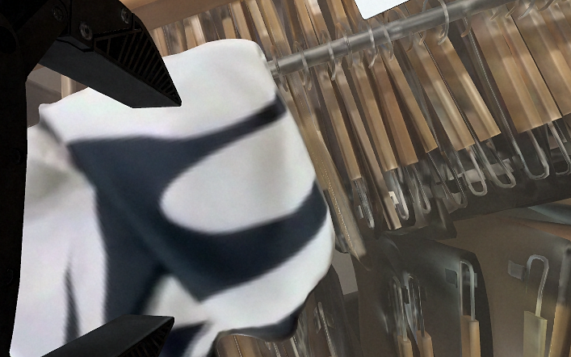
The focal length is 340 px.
Compute the depth of the white tag located at (371,3) in camera coordinates. Reply in plain English. Seen from the camera, the white tag located at (371,3) lies at a depth of 9.0 inches.
Relative to the camera, is the spot at pixel (174,167) farther off than the spot at pixel (116,72)? yes
Please report the distance between the lens and the spot at pixel (58,227). Reply in plain English. The spot at pixel (58,227) is at a depth of 7.8 inches.
